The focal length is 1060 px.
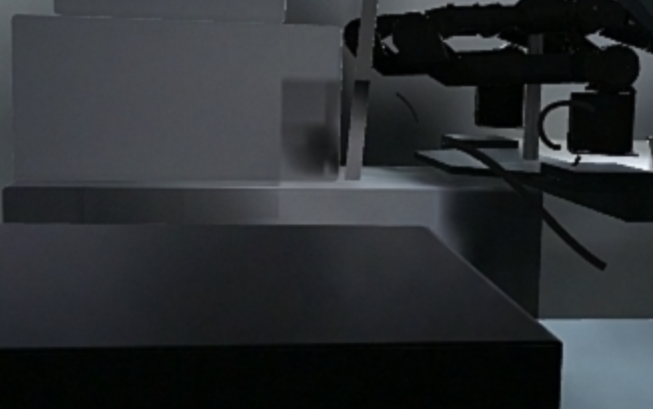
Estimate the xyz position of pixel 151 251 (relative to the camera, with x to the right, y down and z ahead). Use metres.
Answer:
(-0.071, 0.019, 0.439)

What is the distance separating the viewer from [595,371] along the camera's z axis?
519mm

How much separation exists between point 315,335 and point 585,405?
8.13 inches

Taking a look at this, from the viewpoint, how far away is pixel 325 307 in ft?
1.119

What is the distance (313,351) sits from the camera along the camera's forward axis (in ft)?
0.965

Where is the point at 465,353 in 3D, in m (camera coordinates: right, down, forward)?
(0.039, 0.042, 0.298)

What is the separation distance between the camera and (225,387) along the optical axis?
0.963 feet

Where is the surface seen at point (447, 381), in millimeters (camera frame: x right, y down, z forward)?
(34, 50, 299)

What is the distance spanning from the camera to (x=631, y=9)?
0.760 meters

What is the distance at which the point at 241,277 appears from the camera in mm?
388

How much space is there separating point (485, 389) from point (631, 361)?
0.869ft

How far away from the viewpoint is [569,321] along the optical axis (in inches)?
24.59

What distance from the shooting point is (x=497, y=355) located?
299mm

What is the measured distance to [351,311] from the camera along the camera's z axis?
336 mm

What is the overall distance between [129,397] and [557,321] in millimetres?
384
